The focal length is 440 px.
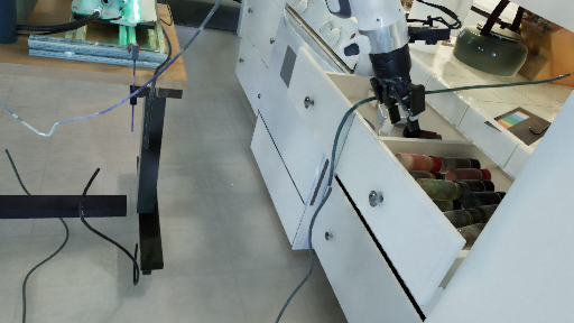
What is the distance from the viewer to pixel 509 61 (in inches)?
47.40

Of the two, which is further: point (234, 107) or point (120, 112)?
point (234, 107)

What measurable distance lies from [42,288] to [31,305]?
65 millimetres

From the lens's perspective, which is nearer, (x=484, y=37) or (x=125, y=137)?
(x=484, y=37)

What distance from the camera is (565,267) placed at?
529 mm

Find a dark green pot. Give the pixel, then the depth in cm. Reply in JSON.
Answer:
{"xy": [472, 42], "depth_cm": 122.5}

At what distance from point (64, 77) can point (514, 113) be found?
1036mm

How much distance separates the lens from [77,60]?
1.039 m

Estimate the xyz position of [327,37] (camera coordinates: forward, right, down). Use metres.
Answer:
(1.446, 0.135, -0.409)

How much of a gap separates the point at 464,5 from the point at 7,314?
158.6cm

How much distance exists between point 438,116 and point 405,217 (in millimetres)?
731

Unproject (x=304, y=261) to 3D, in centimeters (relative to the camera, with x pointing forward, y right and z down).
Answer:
(175.4, 7.0, 40.2)

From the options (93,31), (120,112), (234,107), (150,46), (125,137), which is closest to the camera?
(150,46)

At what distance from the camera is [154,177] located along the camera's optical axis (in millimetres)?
1532

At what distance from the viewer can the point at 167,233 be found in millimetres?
1706

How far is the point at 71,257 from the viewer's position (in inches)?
59.51

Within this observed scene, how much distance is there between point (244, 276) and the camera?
5.319 ft

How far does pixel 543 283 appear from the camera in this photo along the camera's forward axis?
555 mm
